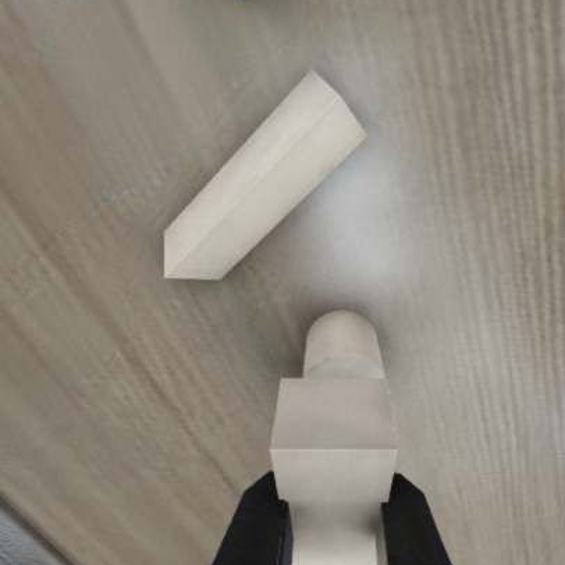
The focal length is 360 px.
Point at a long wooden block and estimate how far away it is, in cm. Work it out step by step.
Position in the image: (355, 462)
Endpoints: (275, 482), (391, 482)
Apparent size = 391 - 275 = 116 px
Actual size ≈ 2.8 cm
Distance from the camera = focal length × actual size / apparent size = 360 × 2.8 / 116 = 8.7 cm
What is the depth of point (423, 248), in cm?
13.6
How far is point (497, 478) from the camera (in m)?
0.187
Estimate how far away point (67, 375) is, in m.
0.158
